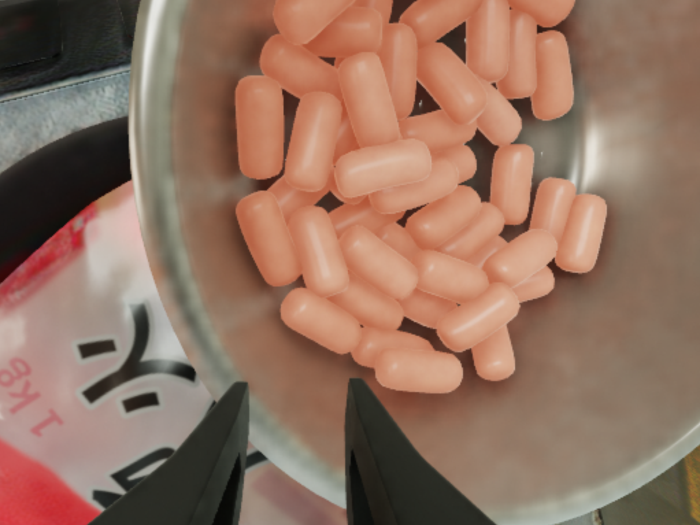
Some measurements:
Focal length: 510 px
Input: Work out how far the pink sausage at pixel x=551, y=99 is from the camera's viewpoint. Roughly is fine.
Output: 25 centimetres
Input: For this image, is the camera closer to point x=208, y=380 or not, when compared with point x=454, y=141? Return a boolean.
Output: true
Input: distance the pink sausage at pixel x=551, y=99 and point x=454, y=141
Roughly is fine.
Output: 5 centimetres
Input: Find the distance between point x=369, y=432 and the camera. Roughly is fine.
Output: 8 centimetres
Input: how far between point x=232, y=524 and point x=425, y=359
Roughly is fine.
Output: 14 centimetres
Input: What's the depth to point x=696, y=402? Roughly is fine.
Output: 21 centimetres
